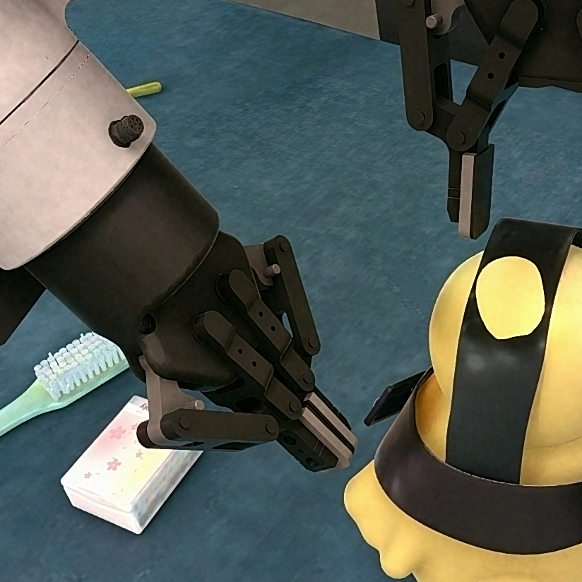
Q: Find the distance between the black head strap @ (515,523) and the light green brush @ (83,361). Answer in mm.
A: 352 mm
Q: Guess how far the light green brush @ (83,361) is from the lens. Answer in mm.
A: 708 mm
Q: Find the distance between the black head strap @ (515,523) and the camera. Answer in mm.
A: 442 mm
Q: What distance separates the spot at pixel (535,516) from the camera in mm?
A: 441 mm
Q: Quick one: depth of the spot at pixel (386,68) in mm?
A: 946 mm
